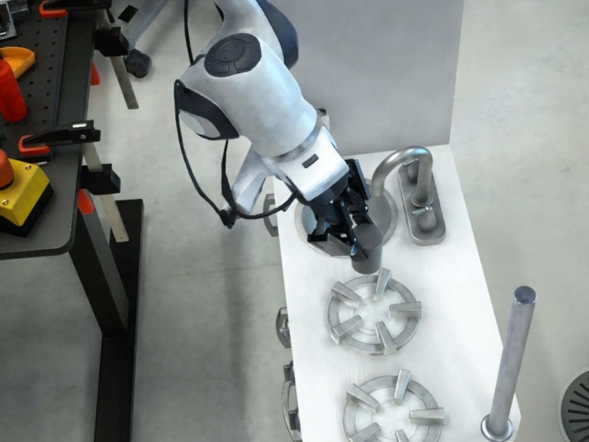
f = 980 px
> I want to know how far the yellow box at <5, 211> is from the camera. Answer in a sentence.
The depth of the yellow box at <5, 211> is 1.20 m.
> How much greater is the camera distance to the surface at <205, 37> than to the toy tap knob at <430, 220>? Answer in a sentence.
The depth of the surface at <205, 37> exceeds that of the toy tap knob at <430, 220> by 0.98 m.
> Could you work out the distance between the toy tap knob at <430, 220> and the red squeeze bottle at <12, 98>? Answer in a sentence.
Going straight from the toy tap knob at <430, 220> to the red squeeze bottle at <12, 98> covers 0.63 m.
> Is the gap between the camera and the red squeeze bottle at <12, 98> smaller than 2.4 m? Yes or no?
Yes
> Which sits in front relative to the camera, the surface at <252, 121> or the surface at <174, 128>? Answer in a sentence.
Between the surface at <174, 128> and the surface at <252, 121>, the nearer to the camera turns out to be the surface at <252, 121>.
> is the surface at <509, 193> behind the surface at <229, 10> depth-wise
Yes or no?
Yes
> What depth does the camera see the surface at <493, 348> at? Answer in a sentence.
From the look of it, the surface at <493, 348> is 1.41 m from the camera.
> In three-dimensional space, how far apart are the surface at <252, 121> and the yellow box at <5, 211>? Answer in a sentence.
The 3D distance between the surface at <252, 121> and the yellow box at <5, 211> comes to 0.33 m.
